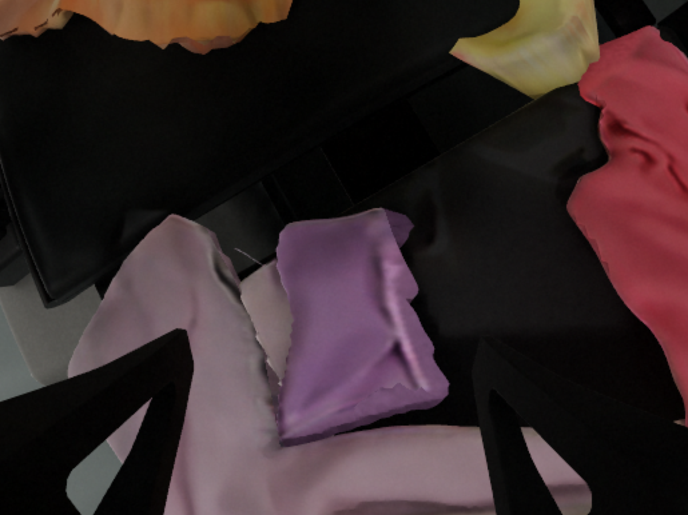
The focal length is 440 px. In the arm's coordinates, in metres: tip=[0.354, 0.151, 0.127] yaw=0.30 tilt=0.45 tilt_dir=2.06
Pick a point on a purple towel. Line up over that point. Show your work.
Purple towel: pixel (366, 291)
Where the gripper would land: (353, 301)
Error right in the picture ≈ 0.006 m
Error up in the picture ≈ 0.005 m
Picture right, in the arm's axes = (cos(yaw), sin(yaw)) = (cos(0.30), sin(0.30)) = (0.955, 0.296)
Picture up, in the arm's axes = (-sin(yaw), cos(yaw)) = (-0.296, 0.955)
Move = error right × picture right + error up × picture up = 0.006 × (0.955, 0.296) + 0.005 × (-0.296, 0.955) = (0.004, 0.007) m
New position = tip + move = (0.354, 0.151) + (0.004, 0.007) = (0.358, 0.158) m
Distance to move = √(0.004² + 0.007²) = 0.008 m
Already lined up (within 0.02 m)? 0.008 < 0.02, so yes
